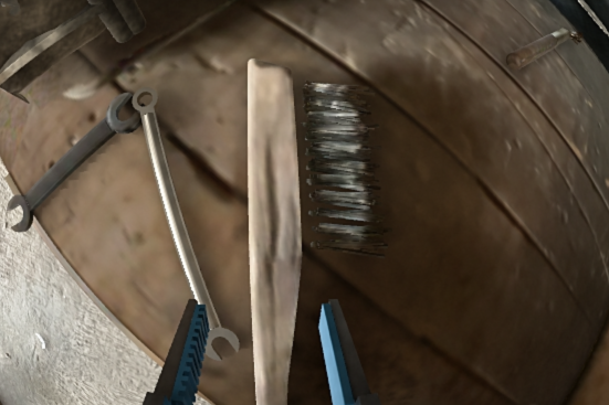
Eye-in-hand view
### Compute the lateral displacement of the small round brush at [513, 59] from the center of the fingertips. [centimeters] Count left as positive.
-20.9

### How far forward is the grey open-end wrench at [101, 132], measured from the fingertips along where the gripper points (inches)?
2.9

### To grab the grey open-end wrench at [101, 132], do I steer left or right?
left

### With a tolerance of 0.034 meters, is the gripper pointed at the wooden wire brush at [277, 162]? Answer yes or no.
no

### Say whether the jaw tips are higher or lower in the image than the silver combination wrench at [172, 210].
lower

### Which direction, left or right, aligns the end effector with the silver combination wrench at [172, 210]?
left

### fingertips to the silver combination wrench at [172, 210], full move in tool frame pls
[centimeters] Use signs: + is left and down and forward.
4.9, -2.6, 5.0

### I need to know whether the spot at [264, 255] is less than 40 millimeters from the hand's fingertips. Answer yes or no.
yes

